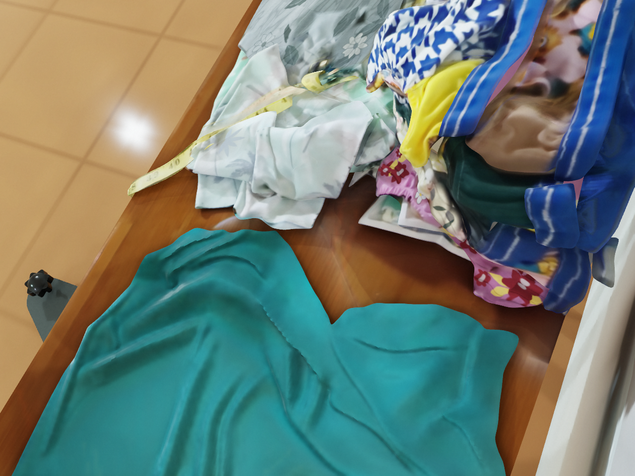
[request] What is the depth value of the yellow tape measure at 176,161? A rough figure will do. Use a full sentence.
[reply] The range from the camera to the yellow tape measure at 176,161 is 65 cm.
[request] What is the depth value of pixel 317,160? A rough figure will do. Use a full sentence.
[reply] The range from the camera to pixel 317,160 is 58 cm.
[request] What is the depth value of pixel 376,410? A rough figure will do. Use a full sentence.
[reply] The range from the camera to pixel 376,410 is 50 cm.
[request] What is the depth value of pixel 161,332? A rough figure will do. Use a full sentence.
[reply] The range from the camera to pixel 161,332 is 58 cm.
[request] What is the depth value of pixel 321,104? A rough figure will do. Use a full sentence.
[reply] The range from the camera to pixel 321,104 is 62 cm.
